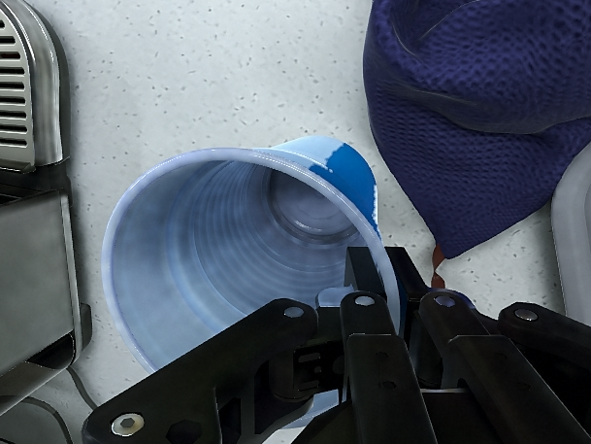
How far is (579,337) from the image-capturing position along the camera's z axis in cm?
11.2

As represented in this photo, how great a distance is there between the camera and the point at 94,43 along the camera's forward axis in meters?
0.404

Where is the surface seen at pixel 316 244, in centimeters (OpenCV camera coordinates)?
(1.1, 1.2, 26.3)

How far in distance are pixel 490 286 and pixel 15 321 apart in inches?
14.46

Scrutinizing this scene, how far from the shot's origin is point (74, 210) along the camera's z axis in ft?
1.526

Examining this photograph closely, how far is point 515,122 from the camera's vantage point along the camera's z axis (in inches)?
10.62

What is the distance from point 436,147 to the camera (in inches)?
12.46

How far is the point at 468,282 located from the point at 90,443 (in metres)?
0.323

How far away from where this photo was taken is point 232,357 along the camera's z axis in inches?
4.01

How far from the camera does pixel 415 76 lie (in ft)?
0.819

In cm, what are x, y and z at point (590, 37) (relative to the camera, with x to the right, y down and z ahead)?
(12.9, -8.0, 21.9)

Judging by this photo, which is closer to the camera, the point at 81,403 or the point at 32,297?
the point at 32,297

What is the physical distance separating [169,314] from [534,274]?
0.266 m

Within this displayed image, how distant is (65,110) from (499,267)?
0.360 metres

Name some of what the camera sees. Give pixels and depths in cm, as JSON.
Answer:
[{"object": "power cord", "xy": [34, 400], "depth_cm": 47.7}]

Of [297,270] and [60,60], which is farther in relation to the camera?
[60,60]

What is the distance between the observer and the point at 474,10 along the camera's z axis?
9.39 inches

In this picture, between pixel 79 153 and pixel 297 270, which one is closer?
pixel 297 270
